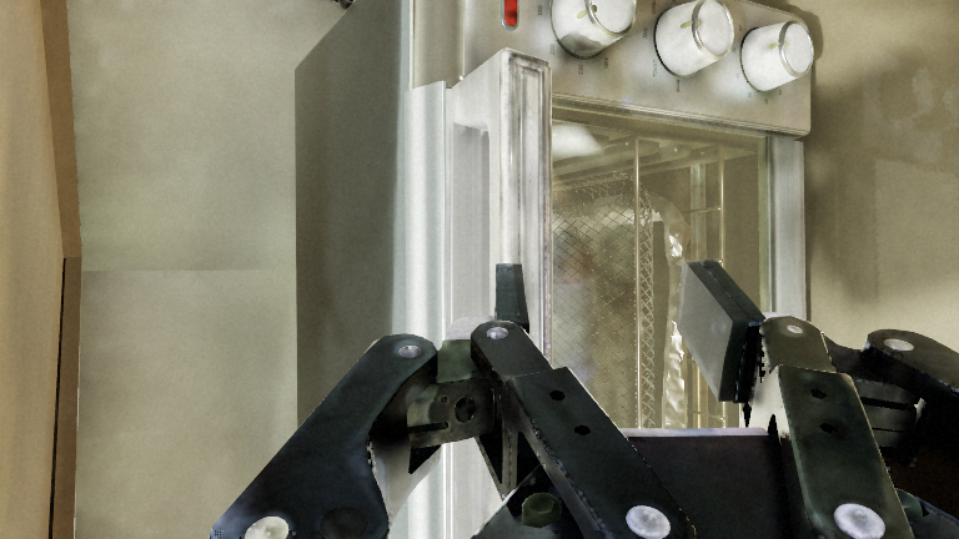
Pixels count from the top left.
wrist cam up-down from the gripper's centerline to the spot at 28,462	Down by 197 mm
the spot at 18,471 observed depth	345 mm
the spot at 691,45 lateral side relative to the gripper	Right
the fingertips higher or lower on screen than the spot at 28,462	Higher
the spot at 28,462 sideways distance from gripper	Left by 328 mm
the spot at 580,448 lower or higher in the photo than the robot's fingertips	Lower
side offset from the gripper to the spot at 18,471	Left by 303 mm
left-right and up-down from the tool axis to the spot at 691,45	Right by 70 mm, then up by 55 mm
